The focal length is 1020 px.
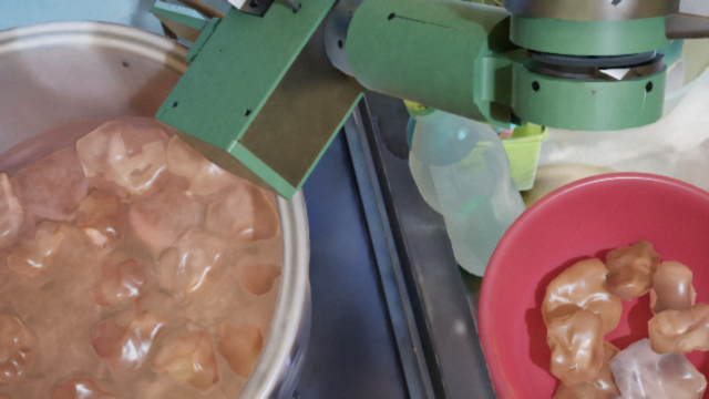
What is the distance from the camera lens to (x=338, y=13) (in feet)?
1.429

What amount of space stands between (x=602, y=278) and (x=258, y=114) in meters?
0.369

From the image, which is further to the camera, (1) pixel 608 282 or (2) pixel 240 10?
(1) pixel 608 282

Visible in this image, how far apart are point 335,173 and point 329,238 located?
0.174 feet

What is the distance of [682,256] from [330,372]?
0.265 metres

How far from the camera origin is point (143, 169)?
2.285ft

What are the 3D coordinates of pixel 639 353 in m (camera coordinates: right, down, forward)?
(0.193, 0.104, 0.692)

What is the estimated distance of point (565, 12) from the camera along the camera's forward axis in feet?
1.036

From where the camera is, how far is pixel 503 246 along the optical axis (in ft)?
2.169

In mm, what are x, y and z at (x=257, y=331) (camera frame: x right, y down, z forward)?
(-62, 85, 652)

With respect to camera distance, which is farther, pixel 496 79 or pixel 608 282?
pixel 608 282

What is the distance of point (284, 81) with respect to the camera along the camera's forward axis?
43.5cm

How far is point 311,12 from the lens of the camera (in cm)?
44.2

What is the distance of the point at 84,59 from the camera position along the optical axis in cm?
63.3

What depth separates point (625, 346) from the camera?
2.368 feet

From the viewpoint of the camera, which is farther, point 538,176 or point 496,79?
point 538,176

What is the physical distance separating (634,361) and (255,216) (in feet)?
0.899
